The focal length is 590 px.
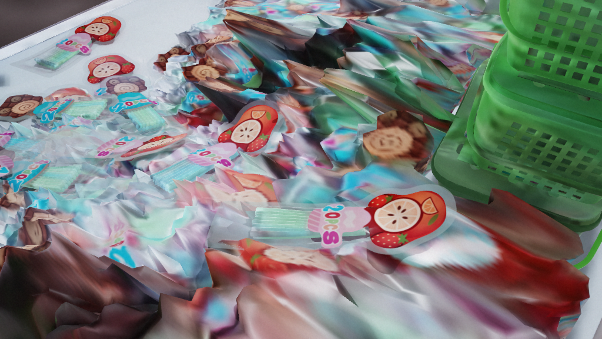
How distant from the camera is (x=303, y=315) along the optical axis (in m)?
0.36

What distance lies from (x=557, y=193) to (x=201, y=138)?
32.0 centimetres

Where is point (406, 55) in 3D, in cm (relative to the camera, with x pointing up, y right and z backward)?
(10.8, 10.0, -56.2)

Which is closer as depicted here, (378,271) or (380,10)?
(378,271)

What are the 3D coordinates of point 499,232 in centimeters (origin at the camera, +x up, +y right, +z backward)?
(-4.5, 14.1, -42.3)

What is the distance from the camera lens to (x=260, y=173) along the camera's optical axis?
1.672 feet

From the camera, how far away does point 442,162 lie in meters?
0.48

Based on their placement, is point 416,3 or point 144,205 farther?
point 416,3

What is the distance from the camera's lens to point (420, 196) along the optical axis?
413mm

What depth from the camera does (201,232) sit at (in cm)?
43.0

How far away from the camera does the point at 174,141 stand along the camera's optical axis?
20.86 inches

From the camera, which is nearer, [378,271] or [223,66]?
[378,271]

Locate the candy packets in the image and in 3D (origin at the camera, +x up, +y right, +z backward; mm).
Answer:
(37, 153), at (15, -246, -555)

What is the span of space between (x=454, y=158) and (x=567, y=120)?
10.8 cm

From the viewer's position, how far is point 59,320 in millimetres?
354

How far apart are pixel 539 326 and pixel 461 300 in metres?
0.05

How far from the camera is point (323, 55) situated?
602 millimetres

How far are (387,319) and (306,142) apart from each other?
0.626ft

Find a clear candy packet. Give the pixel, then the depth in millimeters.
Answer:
[40,60], 745 millimeters
